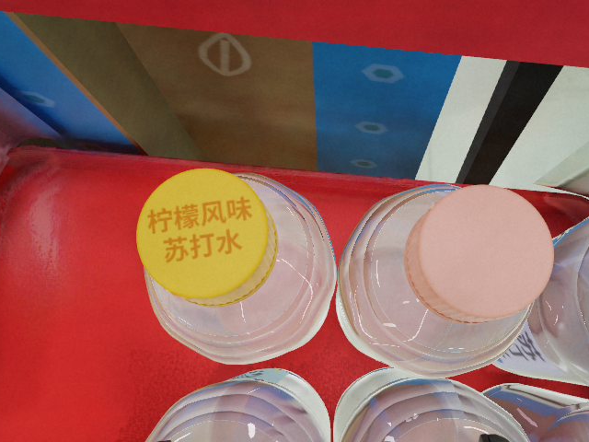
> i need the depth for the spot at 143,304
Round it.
Roughly 0.33 m
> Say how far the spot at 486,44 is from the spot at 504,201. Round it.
Roughly 0.03 m
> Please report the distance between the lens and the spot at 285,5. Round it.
Roughly 0.12 m
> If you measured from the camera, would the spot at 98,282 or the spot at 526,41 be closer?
The spot at 526,41
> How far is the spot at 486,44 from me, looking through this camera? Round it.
Roughly 0.13 m
